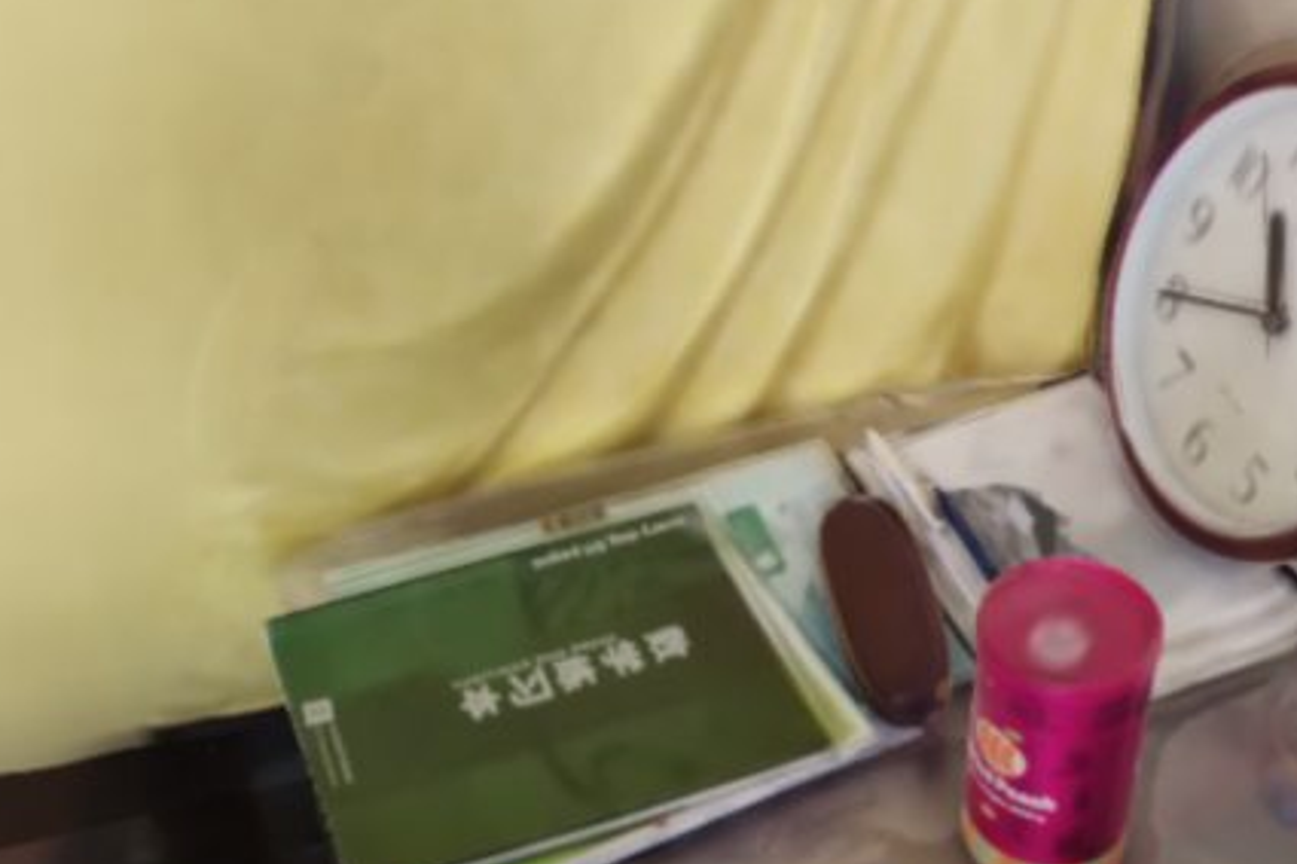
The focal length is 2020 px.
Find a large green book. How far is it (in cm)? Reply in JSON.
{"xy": [590, 715], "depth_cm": 105.6}
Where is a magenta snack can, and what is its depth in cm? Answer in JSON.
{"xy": [1060, 752], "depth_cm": 91.4}
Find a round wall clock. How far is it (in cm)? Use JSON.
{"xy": [1258, 380], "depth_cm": 107.3}
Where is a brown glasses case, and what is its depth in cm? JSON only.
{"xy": [883, 590], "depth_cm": 108.9}
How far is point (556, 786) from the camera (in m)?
1.023
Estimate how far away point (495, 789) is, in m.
1.026
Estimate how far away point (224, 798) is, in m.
1.588
